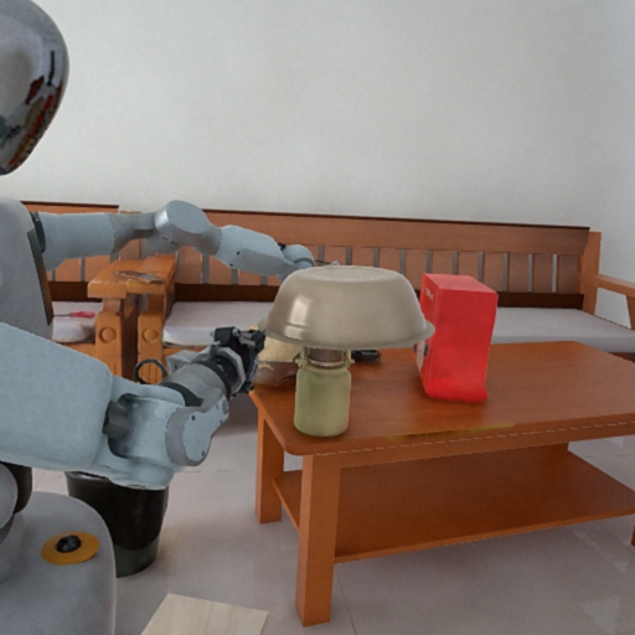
the point at (211, 238) compared to the pale green flask near (318, 401), nearer ... the pale green flask near (318, 401)
depth of the large beige mixing bowl near (349, 310) ... 789 mm
depth offset the point at (453, 359) relative to the point at (104, 633) ... 382 mm
more remote of the point at (25, 541) and the point at (391, 295) ... the point at (25, 541)
the point at (438, 354) camera range ... 1329 mm
